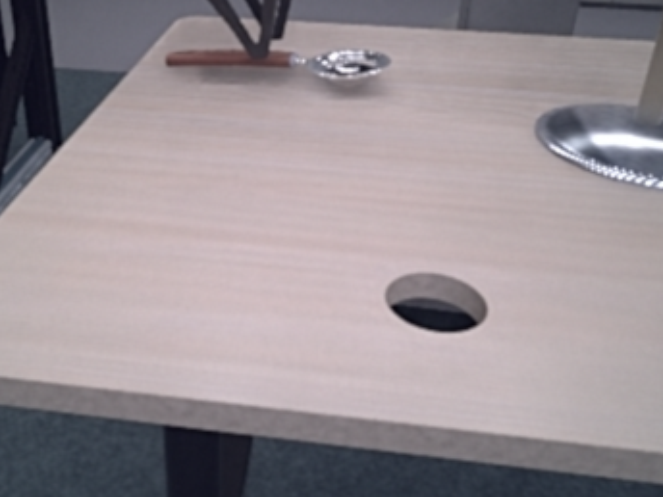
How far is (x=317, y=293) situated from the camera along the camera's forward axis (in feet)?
1.225

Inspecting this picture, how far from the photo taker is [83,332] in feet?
1.093

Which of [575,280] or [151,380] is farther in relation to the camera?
[575,280]

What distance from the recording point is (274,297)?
0.368 metres

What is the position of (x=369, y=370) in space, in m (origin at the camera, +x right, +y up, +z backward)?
(0.016, -0.053, -0.328)

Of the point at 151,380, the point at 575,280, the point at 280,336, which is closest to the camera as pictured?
the point at 151,380

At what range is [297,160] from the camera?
0.502 metres

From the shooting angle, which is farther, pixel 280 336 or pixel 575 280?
pixel 575 280

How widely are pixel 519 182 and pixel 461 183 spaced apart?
1.56 inches

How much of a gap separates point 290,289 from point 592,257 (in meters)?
0.172

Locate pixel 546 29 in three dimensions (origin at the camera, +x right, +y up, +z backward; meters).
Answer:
(0.333, 0.343, -1.155)

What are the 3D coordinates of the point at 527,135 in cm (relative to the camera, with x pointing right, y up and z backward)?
(14.6, 8.6, -56.5)

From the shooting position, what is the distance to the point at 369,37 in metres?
0.769

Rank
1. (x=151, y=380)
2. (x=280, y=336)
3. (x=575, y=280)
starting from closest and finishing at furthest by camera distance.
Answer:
1. (x=151, y=380)
2. (x=280, y=336)
3. (x=575, y=280)

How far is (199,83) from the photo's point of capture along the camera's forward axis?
62.1cm

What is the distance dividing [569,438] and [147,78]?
0.467 metres

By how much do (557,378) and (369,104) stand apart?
32.5 centimetres

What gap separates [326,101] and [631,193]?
9.48 inches

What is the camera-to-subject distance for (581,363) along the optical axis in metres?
0.345

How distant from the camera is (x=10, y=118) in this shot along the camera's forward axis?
163.6 centimetres

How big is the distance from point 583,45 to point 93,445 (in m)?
0.848

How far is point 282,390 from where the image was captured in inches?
12.35
